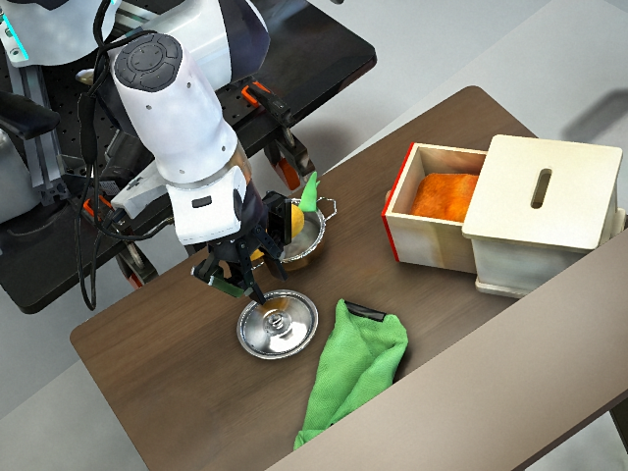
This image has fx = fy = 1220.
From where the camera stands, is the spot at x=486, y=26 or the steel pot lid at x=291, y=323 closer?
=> the steel pot lid at x=291, y=323
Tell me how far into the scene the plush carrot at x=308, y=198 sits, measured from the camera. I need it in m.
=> 1.5 metres
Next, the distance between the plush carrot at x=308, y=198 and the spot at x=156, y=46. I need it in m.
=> 0.4 metres
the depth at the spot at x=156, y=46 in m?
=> 1.2 metres
